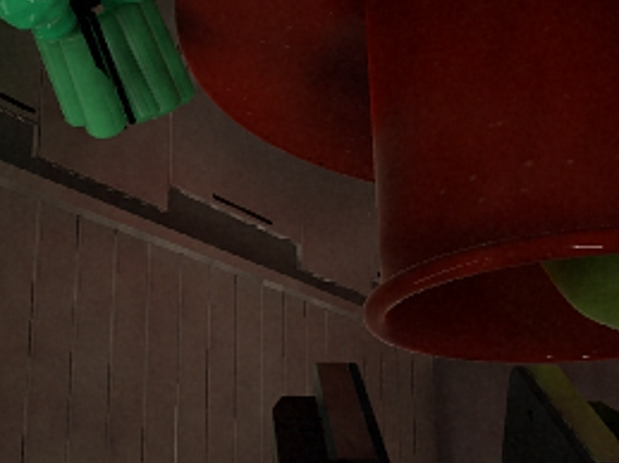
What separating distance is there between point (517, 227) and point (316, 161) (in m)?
0.13

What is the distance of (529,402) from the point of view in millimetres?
160

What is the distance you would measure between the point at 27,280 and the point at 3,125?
3.4 cm

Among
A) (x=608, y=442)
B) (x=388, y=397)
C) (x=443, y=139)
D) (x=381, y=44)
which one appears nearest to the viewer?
(x=608, y=442)

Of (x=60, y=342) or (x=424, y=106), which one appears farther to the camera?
(x=60, y=342)

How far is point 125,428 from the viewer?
0.24 m

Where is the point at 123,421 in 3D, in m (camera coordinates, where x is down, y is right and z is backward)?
(0.044, -0.043, -0.243)

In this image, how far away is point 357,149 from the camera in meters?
0.31

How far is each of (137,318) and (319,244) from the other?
9.8 centimetres

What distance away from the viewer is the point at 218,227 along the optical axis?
291 millimetres

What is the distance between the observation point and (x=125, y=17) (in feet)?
0.64

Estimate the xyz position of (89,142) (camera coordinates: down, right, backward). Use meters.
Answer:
(-0.021, -0.051, -0.243)

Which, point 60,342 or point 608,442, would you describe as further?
point 60,342

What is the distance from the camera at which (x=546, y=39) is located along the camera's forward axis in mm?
192

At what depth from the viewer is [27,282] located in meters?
0.22

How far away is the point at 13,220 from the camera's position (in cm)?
22.0

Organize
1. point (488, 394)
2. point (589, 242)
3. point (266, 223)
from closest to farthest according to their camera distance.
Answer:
point (589, 242) < point (266, 223) < point (488, 394)

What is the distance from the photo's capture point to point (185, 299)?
0.895 feet

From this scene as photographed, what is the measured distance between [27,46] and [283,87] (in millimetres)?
68

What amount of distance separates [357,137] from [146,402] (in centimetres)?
10.0

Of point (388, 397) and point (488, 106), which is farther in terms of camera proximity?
point (388, 397)

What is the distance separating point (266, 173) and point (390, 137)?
10.7 cm

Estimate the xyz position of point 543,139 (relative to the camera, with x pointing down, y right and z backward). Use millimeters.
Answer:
(-16, 40, -186)
